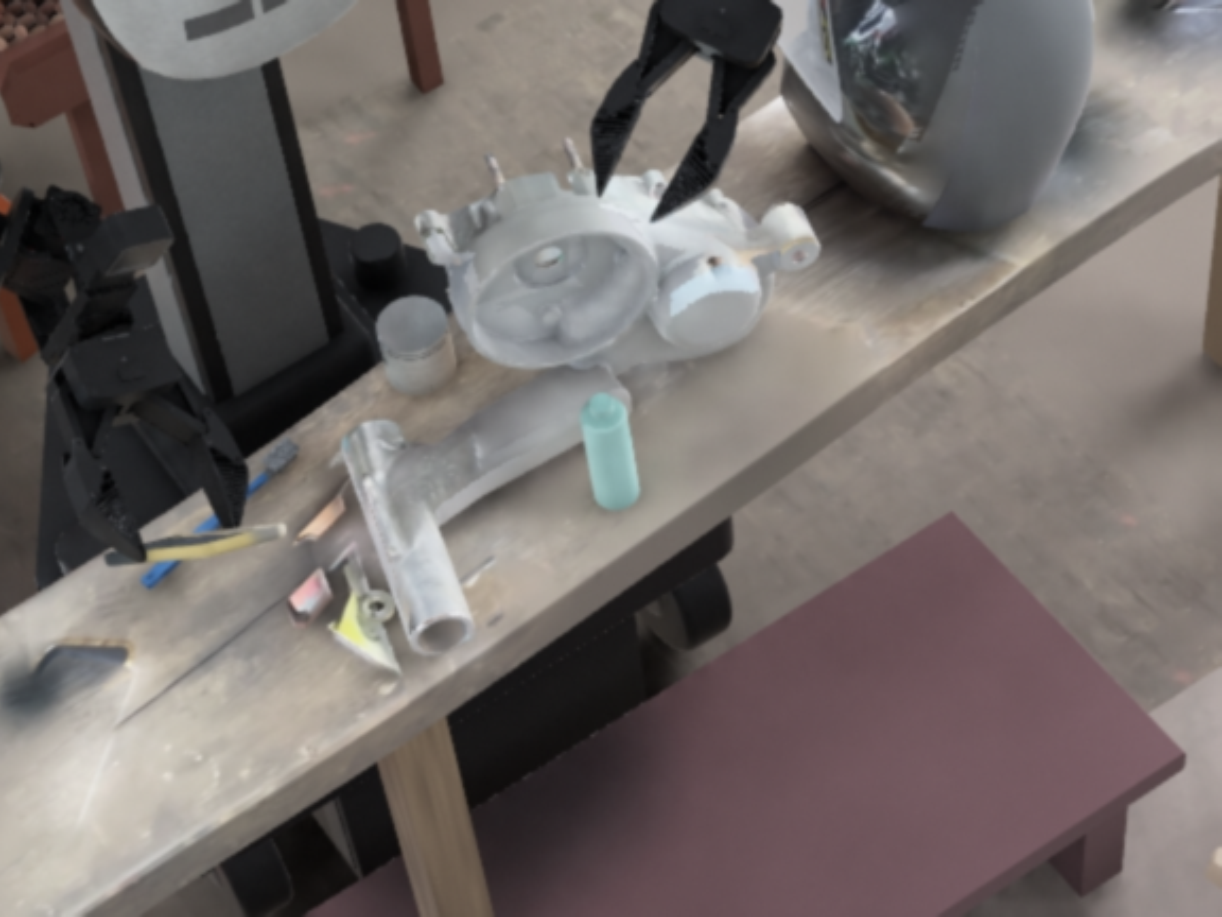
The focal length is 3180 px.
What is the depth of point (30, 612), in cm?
251.9
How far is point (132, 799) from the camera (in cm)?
240.4
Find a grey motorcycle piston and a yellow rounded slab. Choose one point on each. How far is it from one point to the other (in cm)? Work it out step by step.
Grey motorcycle piston: at (416, 327), depth ≈ 255.6 cm
Yellow rounded slab: at (251, 535), depth ≈ 219.8 cm
Gap across the image ≈ 19.6 cm
Depth gap = 255.6 − 219.8 = 35.8 cm
Total distance = √(gap across the image² + depth gap²) = √(19.6² + 35.8²) = 40.8 cm
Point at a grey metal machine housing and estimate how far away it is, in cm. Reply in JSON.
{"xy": [508, 306], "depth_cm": 247.3}
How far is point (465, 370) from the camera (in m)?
2.603
